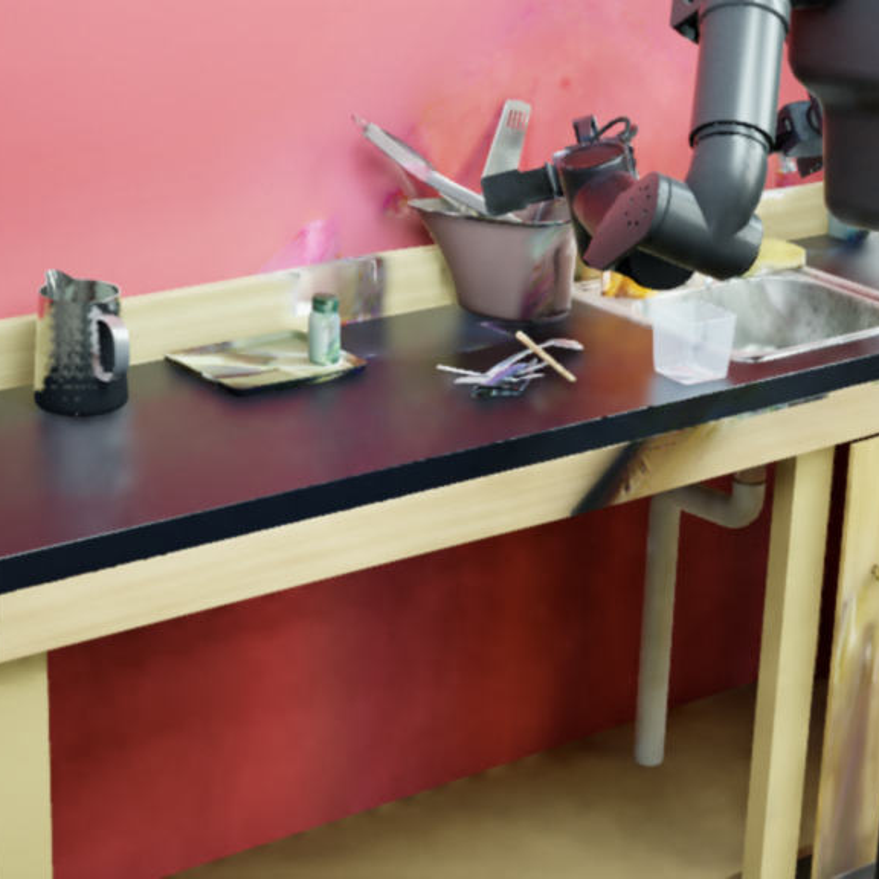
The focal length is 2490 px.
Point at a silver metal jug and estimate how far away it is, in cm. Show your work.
Position in the image: (83, 353)
Edges: (80, 416), (85, 279)
Size in the image = √((85 - 80)² + (416 - 279)²) = 137 px
Real size ≈ 16.5 cm
Distance = focal length × real size / size in the image = 2490 × 16.5 / 137 = 299.9 cm
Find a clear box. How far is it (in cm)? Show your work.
Position in the image: (693, 331)
Edges: (653, 342), (732, 342)
Size in the image = 732 - 653 = 79 px
Real size ≈ 9.6 cm
Distance = focal length × real size / size in the image = 2490 × 9.6 / 79 = 302.6 cm
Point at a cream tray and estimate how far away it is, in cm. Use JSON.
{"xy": [281, 370], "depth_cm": 299.5}
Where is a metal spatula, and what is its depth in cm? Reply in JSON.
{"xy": [508, 159], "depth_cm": 329.0}
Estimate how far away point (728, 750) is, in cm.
373.6
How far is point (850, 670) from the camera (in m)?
3.306
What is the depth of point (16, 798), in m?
2.556
